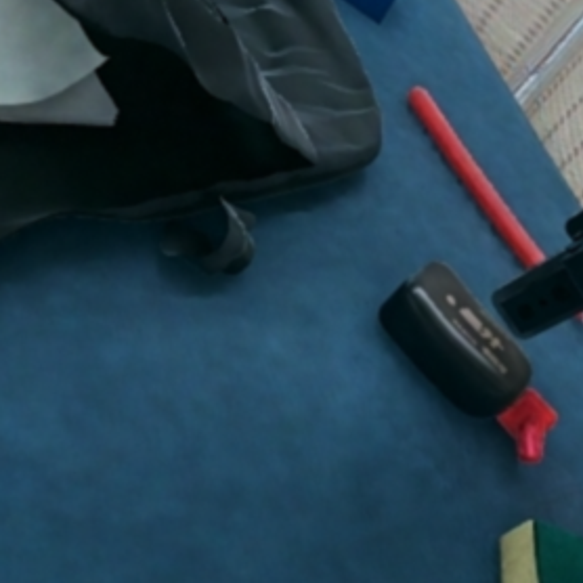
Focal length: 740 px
The span of the dark brown bottle at (464, 342) along its longest direction is 8 cm.
The dark brown bottle at (464, 342) has a width of 5 cm.
Along the camera's viewing axis, the dark brown bottle at (464, 342) is 36 cm out.
